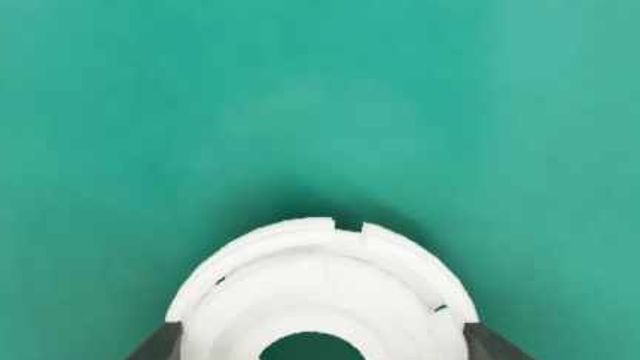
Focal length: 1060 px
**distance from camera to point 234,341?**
~17.5 cm

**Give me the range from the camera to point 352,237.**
~17.1 cm

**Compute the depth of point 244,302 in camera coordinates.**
~16.4 cm

